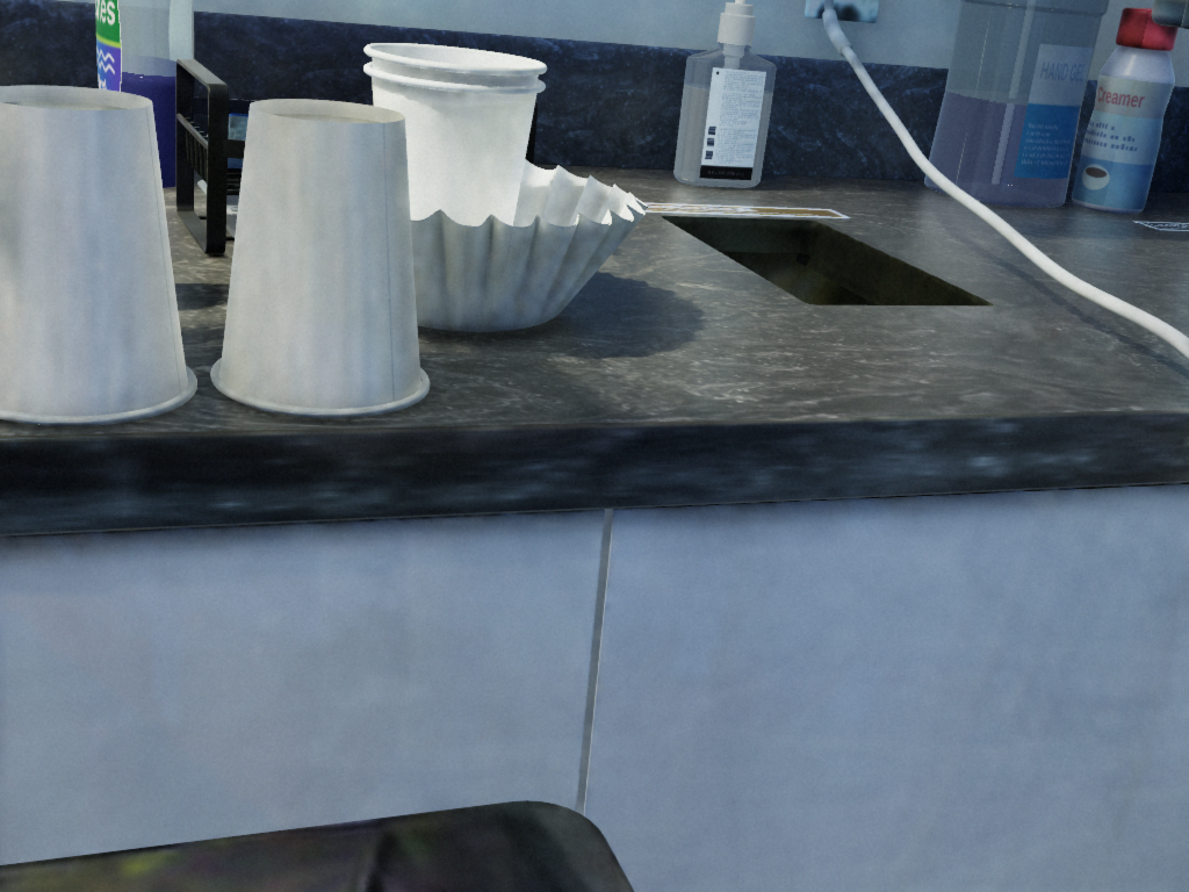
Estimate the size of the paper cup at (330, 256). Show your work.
Physical size ≈ 13.2 cm
Edges: (316, 417), (345, 102)
Size in pixels = sqrt((345 - 316)^2 + (417 - 102)^2) = 316 px
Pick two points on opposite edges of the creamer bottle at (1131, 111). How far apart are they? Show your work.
Physical size ≈ 5.8 cm
Edges: (1095, 102), (1163, 119)
Size in pixels = sqrt((1163 - 1095)^2 + (119 - 102)^2) = 70 px
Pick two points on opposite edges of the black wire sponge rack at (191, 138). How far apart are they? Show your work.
Physical size ≈ 9.3 cm
Edges: (216, 76), (216, 254)
Size in pixels = 254 - 76 = 178 px
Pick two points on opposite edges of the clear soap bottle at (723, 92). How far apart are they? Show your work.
Physical size ≈ 7.3 cm
Edges: (683, 88), (772, 99)
Size in pixels = sqrt((772 - 683)^2 + (99 - 88)^2) = 90 px
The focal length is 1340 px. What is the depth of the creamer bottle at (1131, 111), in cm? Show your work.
Depth = focal length * physical size / size in pixels = 1340 * 5.8 / 70 = 111.0 cm
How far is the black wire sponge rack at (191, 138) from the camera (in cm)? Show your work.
Depth = focal length * physical size / size in pixels = 1340 * 9.3 / 178 = 70.0 cm
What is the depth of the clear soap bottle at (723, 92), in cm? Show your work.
Depth = focal length * physical size / size in pixels = 1340 * 7.3 / 90 = 108.7 cm
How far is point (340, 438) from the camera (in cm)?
50.5
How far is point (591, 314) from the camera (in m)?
0.694
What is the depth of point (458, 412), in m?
0.534
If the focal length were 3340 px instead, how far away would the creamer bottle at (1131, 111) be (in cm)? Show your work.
Depth = focal length * physical size / size in pixels = 3340 * 5.8 / 70 = 276.7 cm
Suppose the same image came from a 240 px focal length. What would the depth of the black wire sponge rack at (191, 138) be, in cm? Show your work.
Depth = focal length * physical size / size in pixels = 240 * 9.3 / 178 = 12.5 cm
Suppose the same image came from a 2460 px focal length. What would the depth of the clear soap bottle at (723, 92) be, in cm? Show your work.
Depth = focal length * physical size / size in pixels = 2460 * 7.3 / 90 = 199.5 cm
